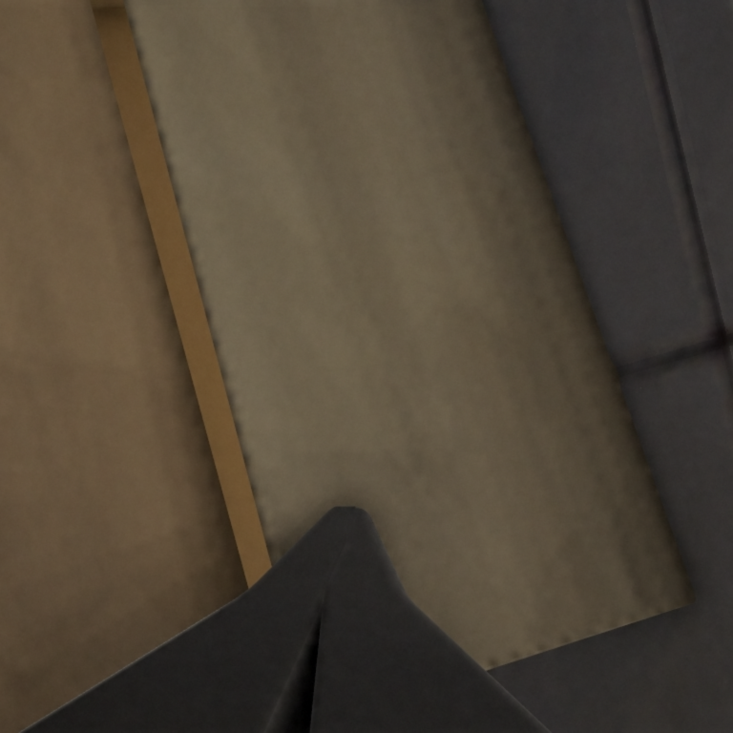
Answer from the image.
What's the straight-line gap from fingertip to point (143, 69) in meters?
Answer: 0.075 m.
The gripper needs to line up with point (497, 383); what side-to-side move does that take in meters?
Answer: Right: 0.020 m.
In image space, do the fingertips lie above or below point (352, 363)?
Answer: Below.
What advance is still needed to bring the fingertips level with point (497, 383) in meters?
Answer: 0.033 m.
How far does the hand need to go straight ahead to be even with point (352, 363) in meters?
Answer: 0.026 m.
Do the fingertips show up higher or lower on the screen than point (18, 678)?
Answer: Higher.
